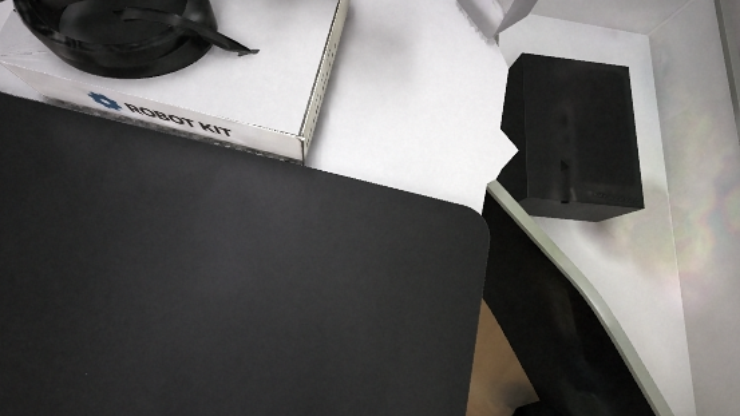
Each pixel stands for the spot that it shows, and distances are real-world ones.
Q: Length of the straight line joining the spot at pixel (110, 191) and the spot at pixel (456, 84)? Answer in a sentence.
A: The real-world distance between the spot at pixel (110, 191) and the spot at pixel (456, 84) is approximately 59.4 centimetres.
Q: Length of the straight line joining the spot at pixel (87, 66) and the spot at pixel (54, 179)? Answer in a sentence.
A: The real-world distance between the spot at pixel (87, 66) and the spot at pixel (54, 179) is approximately 18.4 centimetres.
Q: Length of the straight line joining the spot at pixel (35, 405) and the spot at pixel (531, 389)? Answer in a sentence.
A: The real-world distance between the spot at pixel (35, 405) and the spot at pixel (531, 389) is approximately 131.5 centimetres.
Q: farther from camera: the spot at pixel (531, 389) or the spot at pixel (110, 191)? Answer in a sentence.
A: Between the spot at pixel (531, 389) and the spot at pixel (110, 191), the one lying at greater depth is the spot at pixel (531, 389).
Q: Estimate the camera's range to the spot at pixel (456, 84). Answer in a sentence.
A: The range from the camera to the spot at pixel (456, 84) is 69.9 centimetres.
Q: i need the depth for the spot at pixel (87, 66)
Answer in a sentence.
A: In camera coordinates, the spot at pixel (87, 66) has a depth of 48.4 centimetres.
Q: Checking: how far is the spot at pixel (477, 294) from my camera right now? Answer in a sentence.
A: The z-distance from the camera to the spot at pixel (477, 294) is 58.8 centimetres.
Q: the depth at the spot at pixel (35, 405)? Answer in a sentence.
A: Measured from the camera, the spot at pixel (35, 405) is 47.8 centimetres away.
